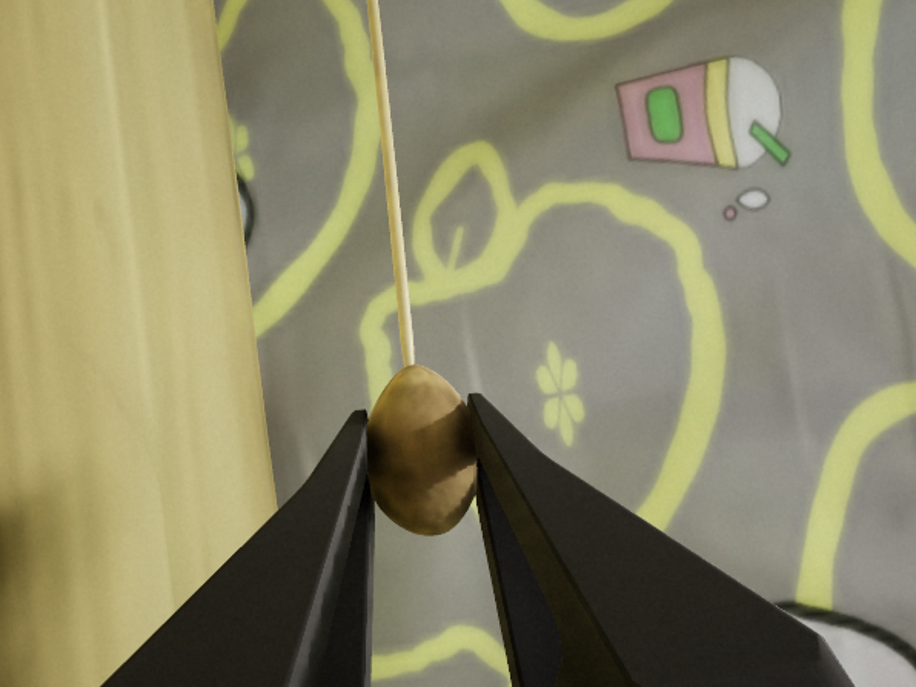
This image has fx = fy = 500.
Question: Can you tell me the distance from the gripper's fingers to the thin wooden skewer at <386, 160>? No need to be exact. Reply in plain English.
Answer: Close to 0.06 metres.

